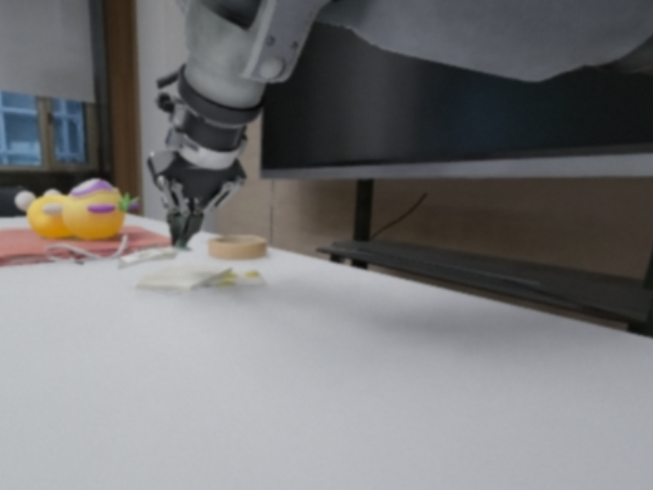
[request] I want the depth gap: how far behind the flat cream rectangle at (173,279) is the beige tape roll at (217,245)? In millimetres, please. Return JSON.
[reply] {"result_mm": 173}
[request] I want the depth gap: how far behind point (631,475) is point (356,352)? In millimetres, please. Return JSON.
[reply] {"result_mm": 93}
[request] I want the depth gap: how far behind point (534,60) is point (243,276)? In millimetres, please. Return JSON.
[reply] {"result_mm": 163}
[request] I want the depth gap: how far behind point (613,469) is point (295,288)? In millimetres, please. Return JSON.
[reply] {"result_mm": 244}
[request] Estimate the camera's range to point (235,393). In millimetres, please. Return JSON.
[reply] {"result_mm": 209}
